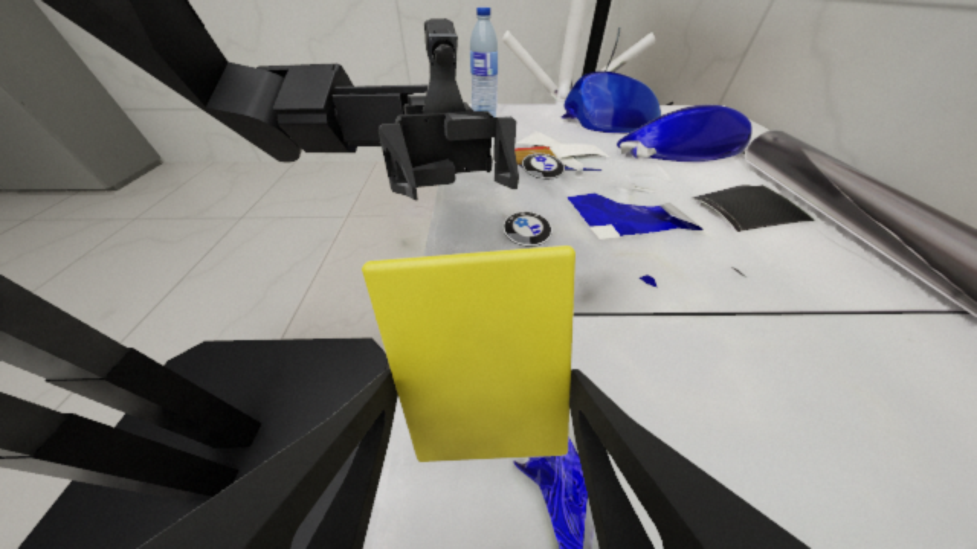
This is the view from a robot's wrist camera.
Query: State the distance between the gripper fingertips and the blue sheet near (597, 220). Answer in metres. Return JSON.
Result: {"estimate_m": 0.404}
